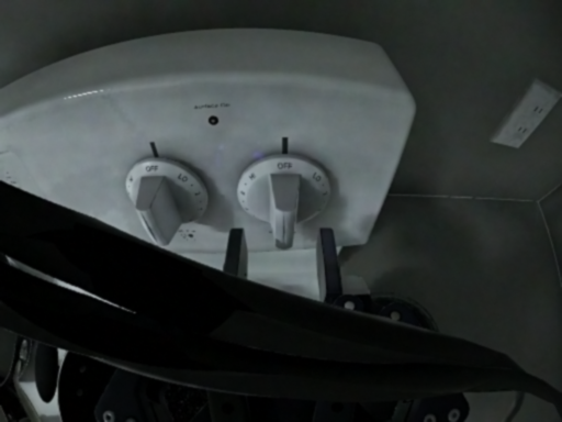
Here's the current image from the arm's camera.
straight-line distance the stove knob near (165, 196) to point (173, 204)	12 mm
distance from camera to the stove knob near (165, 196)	131 mm
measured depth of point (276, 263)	286 mm
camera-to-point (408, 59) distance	182 mm
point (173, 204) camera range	142 mm
